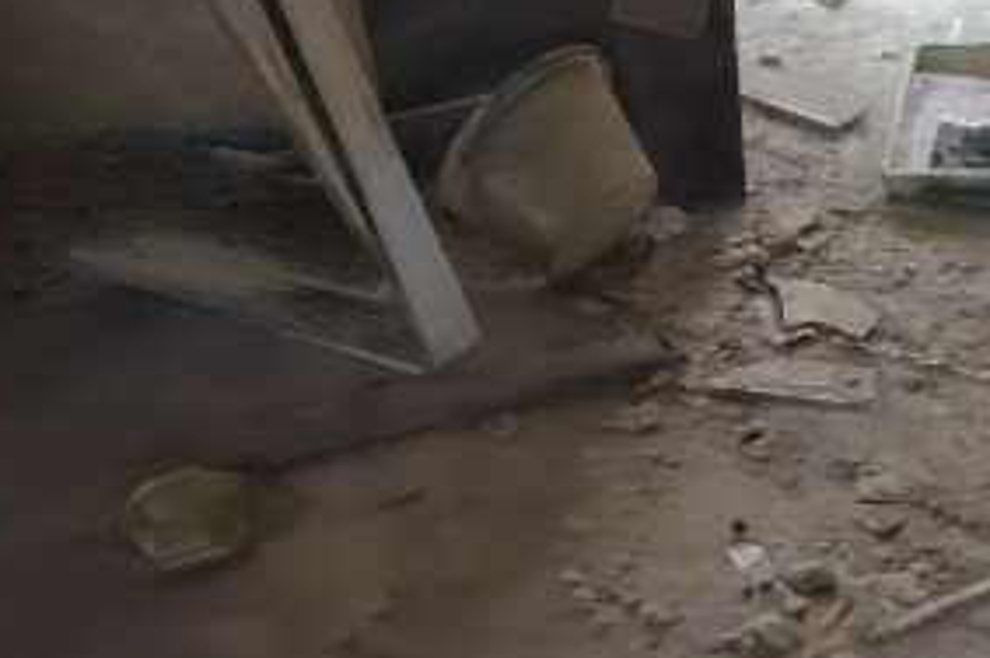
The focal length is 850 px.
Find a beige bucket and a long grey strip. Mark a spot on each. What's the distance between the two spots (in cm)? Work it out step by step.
Beige bucket: pixel (547, 169), depth: about 86.8 cm
Long grey strip: pixel (474, 397), depth: about 87.0 cm
Offset in the image plane: about 24.3 cm
Depth offset = 87.0 - 86.8 = 0.2 cm
Straight-line distance = sqrt(offset in the image plane^2 + depth offset^2) = sqrt(24.3^2 + 0.2^2) = 24.3 cm
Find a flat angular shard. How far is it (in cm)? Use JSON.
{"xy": [820, 306], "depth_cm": 88.8}
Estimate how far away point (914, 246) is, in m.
0.94
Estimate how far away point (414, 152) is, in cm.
113.2
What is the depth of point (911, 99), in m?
1.09
